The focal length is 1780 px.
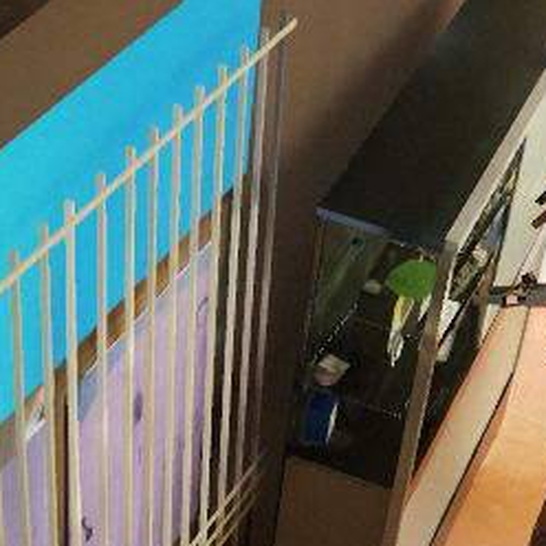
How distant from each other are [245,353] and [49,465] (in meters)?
0.928

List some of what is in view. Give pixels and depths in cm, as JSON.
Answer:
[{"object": "cream barred grille", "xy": [67, 232], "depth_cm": 328.1}]

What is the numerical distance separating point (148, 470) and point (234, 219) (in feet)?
1.968

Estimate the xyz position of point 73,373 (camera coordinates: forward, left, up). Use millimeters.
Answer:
(3506, 389, -196)

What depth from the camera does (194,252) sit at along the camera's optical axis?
152.62 inches

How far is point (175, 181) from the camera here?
367.4 cm

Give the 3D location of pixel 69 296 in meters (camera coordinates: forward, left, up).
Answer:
(3.396, 0.385, -0.044)

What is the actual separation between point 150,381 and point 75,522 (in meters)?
0.348

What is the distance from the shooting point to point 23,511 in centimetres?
350.7

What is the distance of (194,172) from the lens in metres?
3.760

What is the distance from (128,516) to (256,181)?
31.92 inches

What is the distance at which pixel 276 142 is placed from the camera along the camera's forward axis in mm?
4118

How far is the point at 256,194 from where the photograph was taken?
4103 mm

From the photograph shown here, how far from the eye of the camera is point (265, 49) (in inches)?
152.16

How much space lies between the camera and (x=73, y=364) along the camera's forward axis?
3.493m
